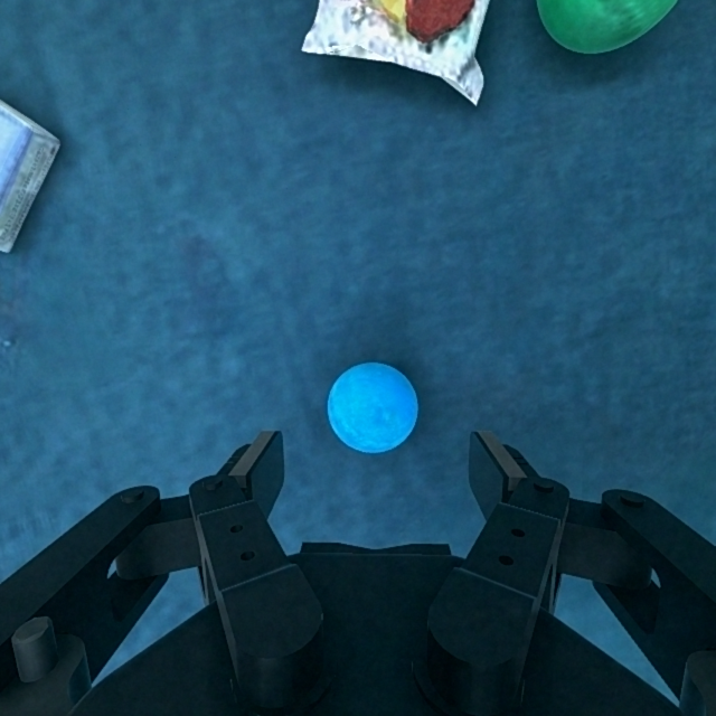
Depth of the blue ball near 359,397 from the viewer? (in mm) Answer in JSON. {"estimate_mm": 201}
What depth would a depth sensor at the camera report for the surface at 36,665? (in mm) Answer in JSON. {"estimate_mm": 62}
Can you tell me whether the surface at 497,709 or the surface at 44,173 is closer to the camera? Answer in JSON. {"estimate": "surface at 497,709"}
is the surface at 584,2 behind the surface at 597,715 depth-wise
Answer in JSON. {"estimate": true}
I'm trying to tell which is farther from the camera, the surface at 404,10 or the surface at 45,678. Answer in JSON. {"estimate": "surface at 404,10"}
